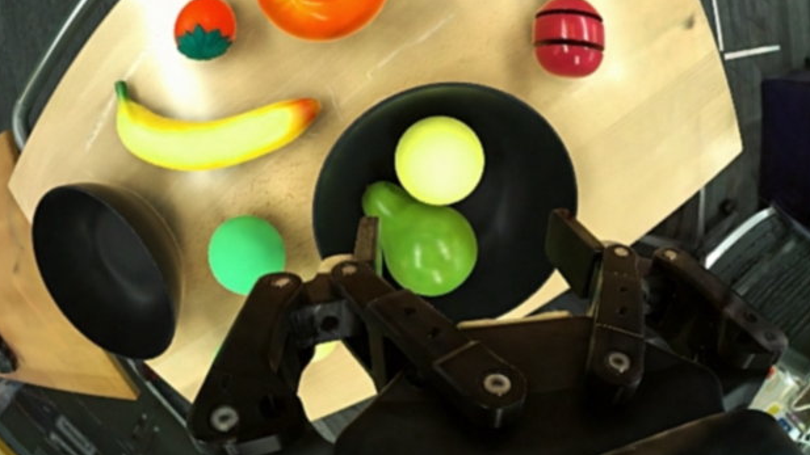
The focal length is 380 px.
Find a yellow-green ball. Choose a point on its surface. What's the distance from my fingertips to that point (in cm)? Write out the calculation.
Where the fingertips would meet: at (462, 228), depth ≈ 16.2 cm
Yellow-green ball: at (429, 158), depth ≈ 22.2 cm
Ahead = object depth - fingertip depth = 22.2 - 16.2 = 6.0 cm
Right of the fingertips ≈ -1.3 cm
Down from the fingertips ≈ -3.5 cm
Total distance = sqrt(ahead^2 + right^2 + down^2) = sqrt(6.0^2 + (-1.3)^2 + (-3.5)^2) = 7.1 cm
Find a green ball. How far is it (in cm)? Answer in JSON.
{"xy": [250, 248], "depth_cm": 23.8}
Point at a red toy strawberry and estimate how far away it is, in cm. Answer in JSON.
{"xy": [201, 28], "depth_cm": 19.5}
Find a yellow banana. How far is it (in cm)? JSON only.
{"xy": [214, 154], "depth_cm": 23.0}
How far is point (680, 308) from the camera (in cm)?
9.6
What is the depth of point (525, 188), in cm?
28.0
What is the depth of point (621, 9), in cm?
25.6
